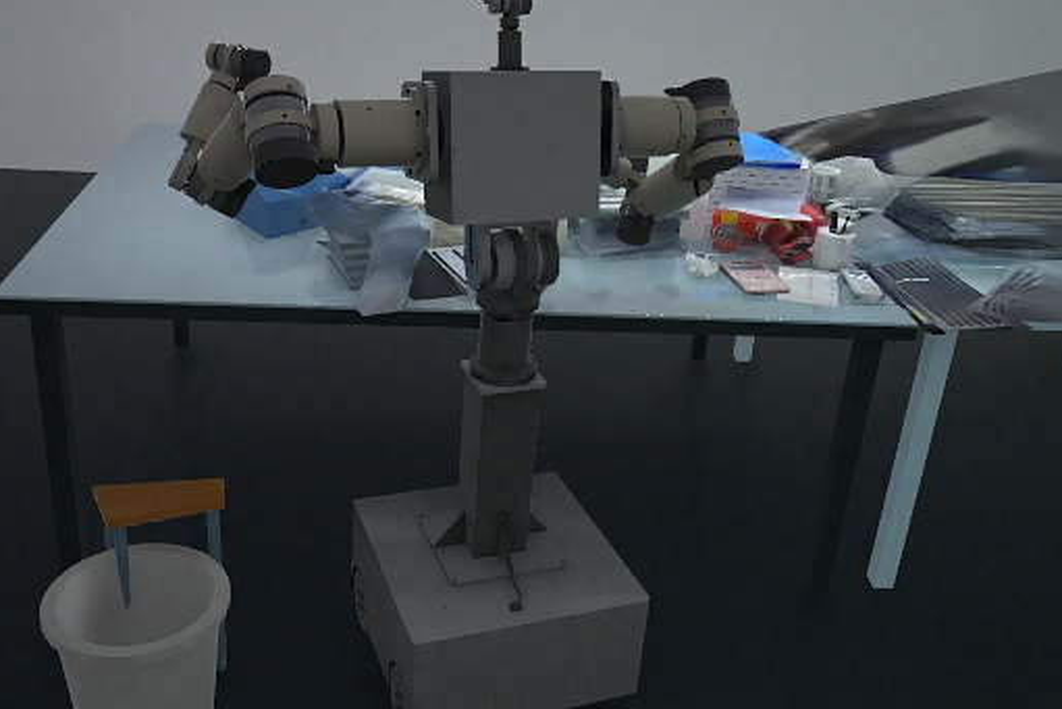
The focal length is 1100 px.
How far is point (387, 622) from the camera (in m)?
2.22
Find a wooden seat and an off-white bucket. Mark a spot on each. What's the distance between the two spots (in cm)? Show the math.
Wooden seat: at (146, 506), depth ≈ 215.5 cm
Off-white bucket: at (167, 593), depth ≈ 220.6 cm
Offset across the image ≈ 18.5 cm
Depth offset = 220.6 - 215.5 = 5.1 cm
Straight-line distance = sqrt(offset across the image^2 + depth offset^2) = sqrt(18.5^2 + 5.1^2) = 19.2 cm
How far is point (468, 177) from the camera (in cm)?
192.2
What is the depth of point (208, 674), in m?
2.08
